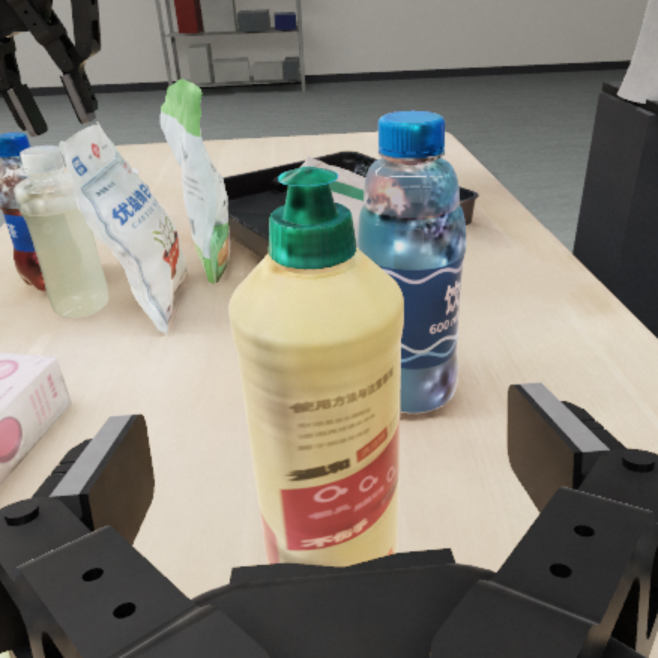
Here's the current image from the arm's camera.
Operator: Which is nearer the fingertip pads, the spot at pixel (337, 182) or the yellow bottle located at (326, 355)?
Robot: the yellow bottle located at (326, 355)
Operator: What planar move lines the claw up with the spot at pixel (310, 528), no forward motion? I need it in centimetres.
Robot: 0.6 centimeters to the left, then 7.0 centimeters down
Operator: Would the gripper still be short of the spot at pixel (310, 528) after advancing 10 centimeters in the direction it points? (yes/no)
Robot: no
